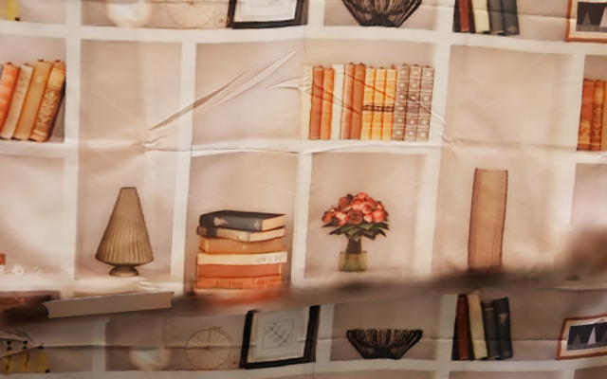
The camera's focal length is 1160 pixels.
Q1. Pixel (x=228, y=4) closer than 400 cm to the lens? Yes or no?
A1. yes

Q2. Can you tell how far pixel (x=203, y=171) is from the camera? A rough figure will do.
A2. 160 cm

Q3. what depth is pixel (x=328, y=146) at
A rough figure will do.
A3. 162 cm

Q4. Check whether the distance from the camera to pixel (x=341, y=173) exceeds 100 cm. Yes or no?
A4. yes

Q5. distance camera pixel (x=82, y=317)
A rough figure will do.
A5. 162 cm

